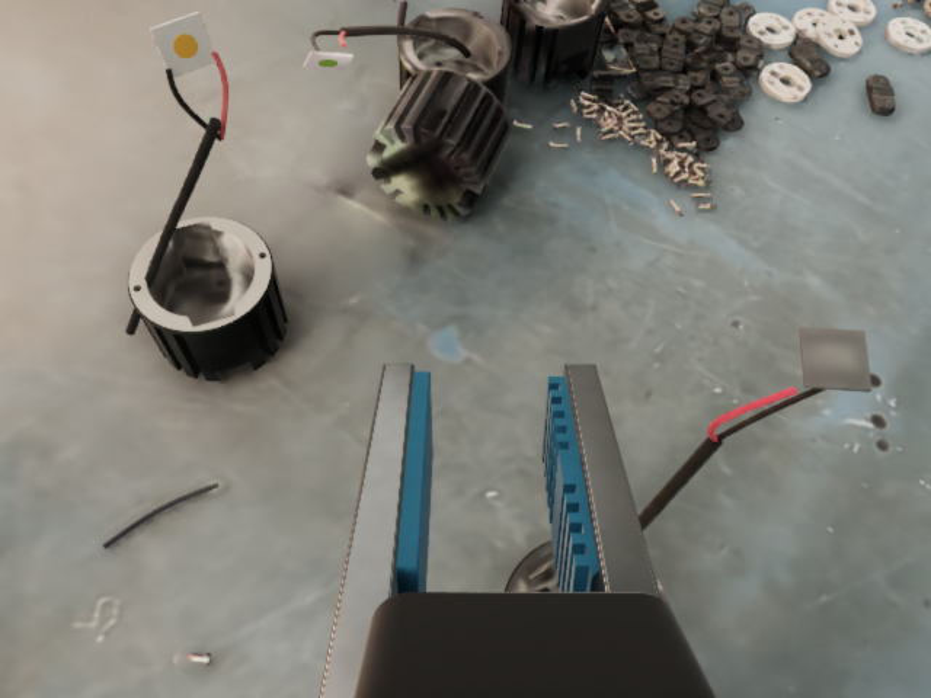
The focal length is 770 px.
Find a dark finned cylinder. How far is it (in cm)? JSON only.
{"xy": [429, 154], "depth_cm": 30.8}
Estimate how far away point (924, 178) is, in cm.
36.9
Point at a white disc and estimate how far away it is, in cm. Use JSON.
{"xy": [786, 92], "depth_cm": 38.8}
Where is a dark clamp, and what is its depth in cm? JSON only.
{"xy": [698, 134], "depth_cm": 36.9}
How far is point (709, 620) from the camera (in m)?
0.263
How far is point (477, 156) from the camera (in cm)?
31.1
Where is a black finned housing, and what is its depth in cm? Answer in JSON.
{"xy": [223, 311], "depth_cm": 29.5}
